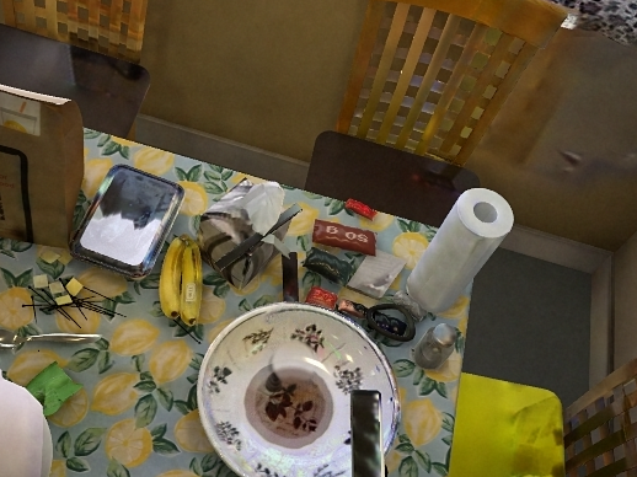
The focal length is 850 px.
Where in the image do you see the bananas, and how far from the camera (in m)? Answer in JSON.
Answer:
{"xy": [192, 263], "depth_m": 1.504}

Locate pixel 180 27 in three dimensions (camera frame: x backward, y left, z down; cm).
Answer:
(-220.2, 35.8, -54.6)

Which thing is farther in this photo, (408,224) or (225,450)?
(408,224)

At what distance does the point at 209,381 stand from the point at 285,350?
0.519ft

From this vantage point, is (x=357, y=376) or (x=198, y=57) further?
(x=198, y=57)

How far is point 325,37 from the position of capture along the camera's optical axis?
2.14m

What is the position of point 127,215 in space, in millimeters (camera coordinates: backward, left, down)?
(-1513, 342, -41)

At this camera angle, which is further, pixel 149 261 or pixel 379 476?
pixel 149 261

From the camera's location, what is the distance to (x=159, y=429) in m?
1.38

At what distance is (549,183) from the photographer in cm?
242.3

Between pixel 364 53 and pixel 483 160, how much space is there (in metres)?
0.60

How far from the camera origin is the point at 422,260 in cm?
154.7

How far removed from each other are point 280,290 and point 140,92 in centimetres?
76.1

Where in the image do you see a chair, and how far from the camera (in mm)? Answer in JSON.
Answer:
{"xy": [348, 173], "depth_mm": 2086}

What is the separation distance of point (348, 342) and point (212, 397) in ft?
0.86

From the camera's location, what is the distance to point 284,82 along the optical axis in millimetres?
2295

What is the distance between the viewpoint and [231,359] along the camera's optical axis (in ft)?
4.71

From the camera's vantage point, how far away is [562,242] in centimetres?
260.6

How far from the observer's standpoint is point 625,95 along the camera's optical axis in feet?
6.92
